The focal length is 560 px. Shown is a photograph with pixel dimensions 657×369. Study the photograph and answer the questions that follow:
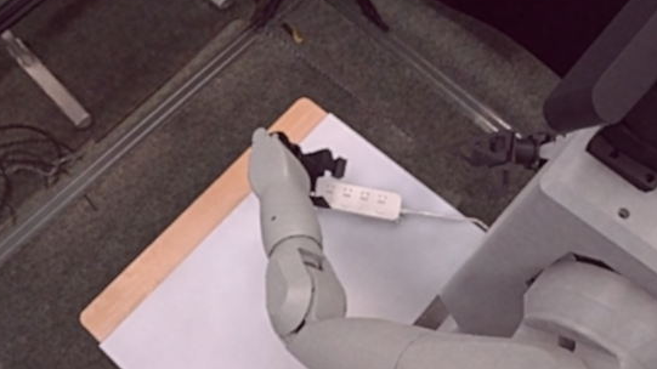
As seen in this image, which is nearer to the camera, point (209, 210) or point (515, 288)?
point (515, 288)

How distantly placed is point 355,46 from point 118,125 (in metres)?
0.99

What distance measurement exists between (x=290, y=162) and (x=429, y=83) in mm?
1330

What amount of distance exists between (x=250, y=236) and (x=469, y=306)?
685mm

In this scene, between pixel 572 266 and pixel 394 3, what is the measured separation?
2086 mm

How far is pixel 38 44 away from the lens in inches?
92.21

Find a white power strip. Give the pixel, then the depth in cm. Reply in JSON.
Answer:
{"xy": [339, 203], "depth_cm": 135.7}

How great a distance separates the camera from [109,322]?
128.0 centimetres

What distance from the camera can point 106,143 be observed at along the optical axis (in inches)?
85.23

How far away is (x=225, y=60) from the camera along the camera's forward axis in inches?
90.46

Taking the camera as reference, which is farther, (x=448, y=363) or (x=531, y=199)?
(x=448, y=363)

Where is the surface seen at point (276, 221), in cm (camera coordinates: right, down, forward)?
(-9.0, 6.4, 94.8)

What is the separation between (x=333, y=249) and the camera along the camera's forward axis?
1.34 m

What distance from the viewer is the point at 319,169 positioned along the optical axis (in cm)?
123.2

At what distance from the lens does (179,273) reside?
1311 mm

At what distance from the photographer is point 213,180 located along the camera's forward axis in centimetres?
211.1

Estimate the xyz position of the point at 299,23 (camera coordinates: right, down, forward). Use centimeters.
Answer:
(-12.6, -65.1, 239.5)

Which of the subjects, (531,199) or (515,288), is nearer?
(531,199)
